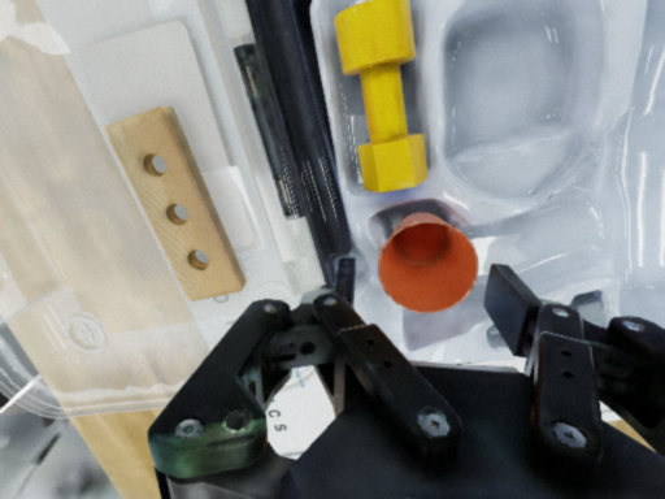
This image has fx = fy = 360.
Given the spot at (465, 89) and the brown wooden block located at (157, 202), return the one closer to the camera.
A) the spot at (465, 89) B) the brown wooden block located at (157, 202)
A)
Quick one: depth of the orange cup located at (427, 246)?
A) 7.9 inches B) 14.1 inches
A)
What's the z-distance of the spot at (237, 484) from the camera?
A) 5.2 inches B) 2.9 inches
B)
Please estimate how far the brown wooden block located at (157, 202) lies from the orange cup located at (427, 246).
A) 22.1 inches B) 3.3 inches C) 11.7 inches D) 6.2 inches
D)
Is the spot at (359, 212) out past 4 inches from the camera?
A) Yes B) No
A)
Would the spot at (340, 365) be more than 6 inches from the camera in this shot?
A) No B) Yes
A)
